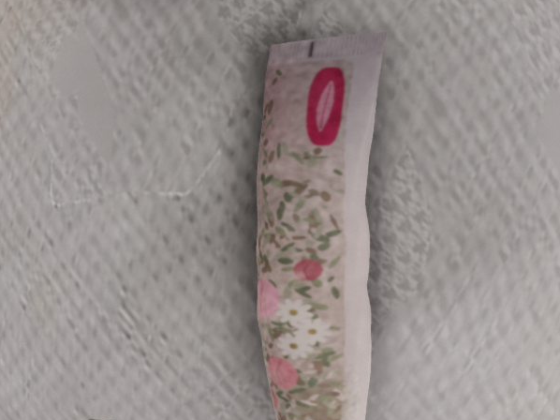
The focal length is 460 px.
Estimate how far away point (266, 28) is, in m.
0.175
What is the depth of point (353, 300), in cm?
17.5
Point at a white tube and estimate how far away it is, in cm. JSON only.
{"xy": [335, 332], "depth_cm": 17.3}
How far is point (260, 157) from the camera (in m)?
0.170
